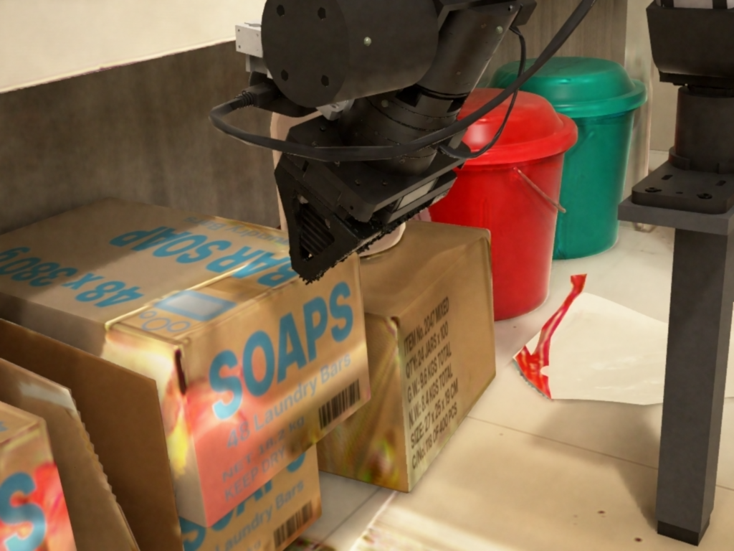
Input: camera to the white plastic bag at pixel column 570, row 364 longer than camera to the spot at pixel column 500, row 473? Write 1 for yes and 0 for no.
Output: 1
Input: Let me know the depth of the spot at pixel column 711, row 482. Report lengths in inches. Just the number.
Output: 33.8
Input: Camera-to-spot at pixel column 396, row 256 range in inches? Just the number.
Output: 41.0
